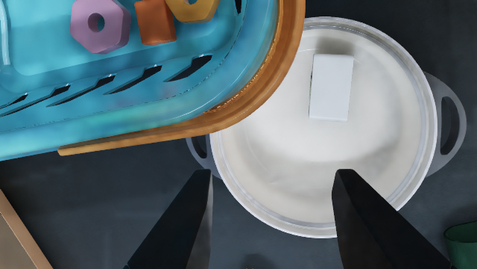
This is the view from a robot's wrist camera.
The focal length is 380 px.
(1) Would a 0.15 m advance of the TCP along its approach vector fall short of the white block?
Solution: no
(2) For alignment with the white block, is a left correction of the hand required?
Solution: no
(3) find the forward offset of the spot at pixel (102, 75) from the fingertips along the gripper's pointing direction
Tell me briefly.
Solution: 0.160 m in the pointing direction.
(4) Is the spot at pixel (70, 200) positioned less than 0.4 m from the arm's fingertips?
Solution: yes
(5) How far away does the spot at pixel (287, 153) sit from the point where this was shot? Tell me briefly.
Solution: About 0.256 m from the camera.
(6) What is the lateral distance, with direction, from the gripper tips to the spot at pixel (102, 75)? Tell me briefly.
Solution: Should be 0.103 m left.
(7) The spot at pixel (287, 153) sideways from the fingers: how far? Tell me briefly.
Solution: 0.024 m right or so.
